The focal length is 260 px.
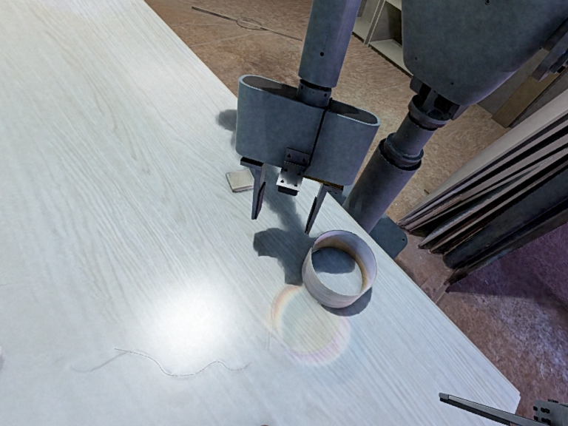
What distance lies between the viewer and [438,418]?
1.165ft

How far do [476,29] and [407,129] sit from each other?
1.204 feet

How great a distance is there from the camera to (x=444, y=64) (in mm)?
498

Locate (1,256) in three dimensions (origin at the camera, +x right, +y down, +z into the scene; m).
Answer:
(-0.376, 0.059, 0.417)

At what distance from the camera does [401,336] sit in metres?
0.415

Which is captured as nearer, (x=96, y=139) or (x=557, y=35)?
(x=557, y=35)

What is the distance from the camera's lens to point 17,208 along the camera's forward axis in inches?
18.08

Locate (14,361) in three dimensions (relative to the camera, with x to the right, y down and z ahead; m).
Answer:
(-0.304, 0.171, 0.352)

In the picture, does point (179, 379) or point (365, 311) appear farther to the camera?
point (365, 311)

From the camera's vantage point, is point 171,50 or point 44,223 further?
point 171,50

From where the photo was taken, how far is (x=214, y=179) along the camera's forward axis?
54.5 centimetres

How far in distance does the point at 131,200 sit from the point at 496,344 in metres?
2.069

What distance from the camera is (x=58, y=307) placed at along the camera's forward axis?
1.276 feet

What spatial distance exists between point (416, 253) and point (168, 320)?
1.658 m

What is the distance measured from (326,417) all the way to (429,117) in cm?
71.9

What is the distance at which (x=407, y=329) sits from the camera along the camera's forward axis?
42.2cm

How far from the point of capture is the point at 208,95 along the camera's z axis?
694mm

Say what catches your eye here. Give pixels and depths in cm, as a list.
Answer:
- small block (242, 181): 53.8 cm
